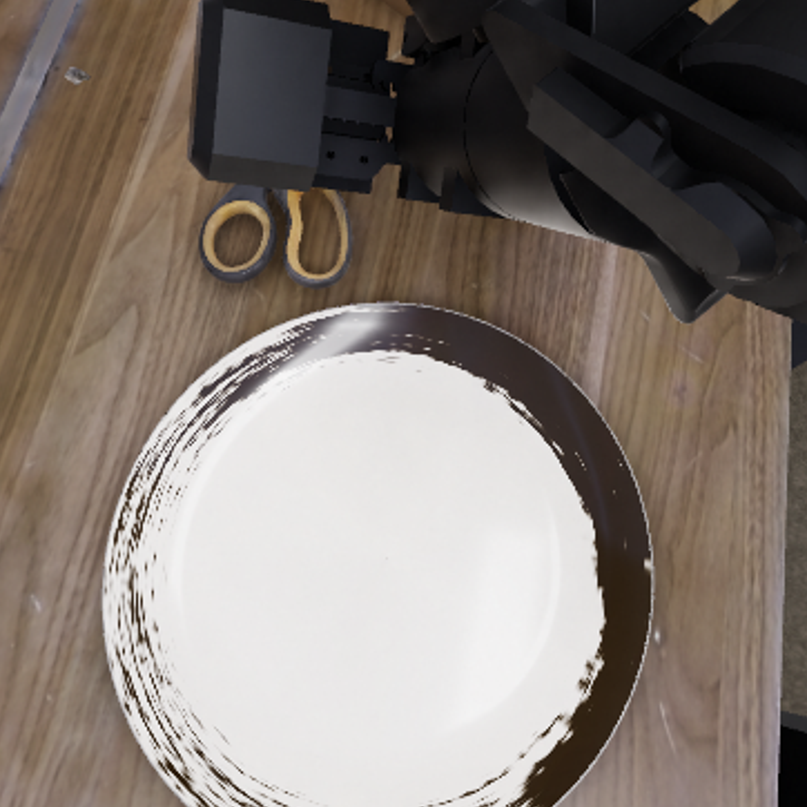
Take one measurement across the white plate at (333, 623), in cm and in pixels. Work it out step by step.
Physical span ≈ 26.1 cm
Opposite edges: (102, 591), (653, 591)
Span in the image = 653 − 102 = 551 px
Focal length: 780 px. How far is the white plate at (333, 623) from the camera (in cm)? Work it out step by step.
Distance = focal length × physical span / span in the image = 780 × 26.1 / 551 = 36.9 cm
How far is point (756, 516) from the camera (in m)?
0.414
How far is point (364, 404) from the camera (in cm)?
41.3
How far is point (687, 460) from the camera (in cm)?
42.2
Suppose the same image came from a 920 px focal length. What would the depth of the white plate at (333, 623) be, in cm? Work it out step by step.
Distance = focal length × physical span / span in the image = 920 × 26.1 / 551 = 43.6 cm
